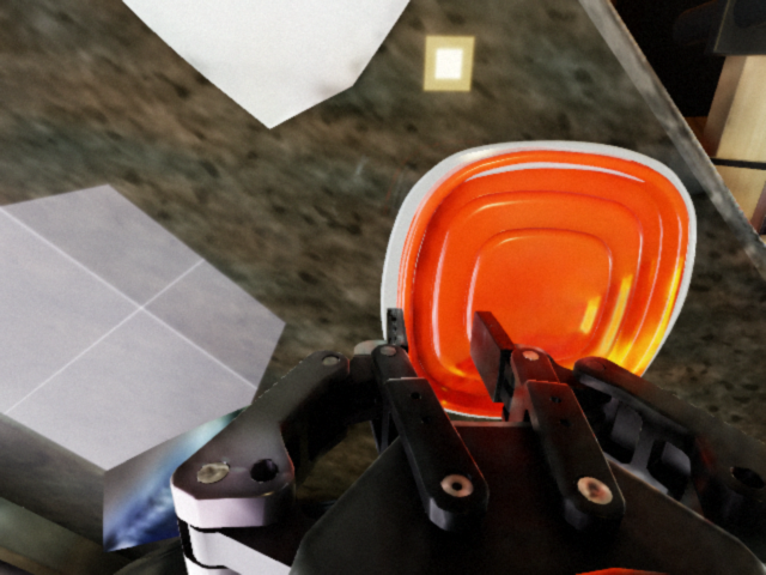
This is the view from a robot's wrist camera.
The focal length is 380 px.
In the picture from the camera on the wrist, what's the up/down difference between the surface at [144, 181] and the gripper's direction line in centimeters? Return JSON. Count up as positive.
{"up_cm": 5.4}
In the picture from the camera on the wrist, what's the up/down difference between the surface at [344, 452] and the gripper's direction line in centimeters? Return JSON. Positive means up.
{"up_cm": -19.8}
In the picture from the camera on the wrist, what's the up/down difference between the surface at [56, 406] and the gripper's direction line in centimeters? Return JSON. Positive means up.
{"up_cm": -13.7}
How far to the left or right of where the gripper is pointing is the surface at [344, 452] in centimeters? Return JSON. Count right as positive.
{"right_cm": -5.8}
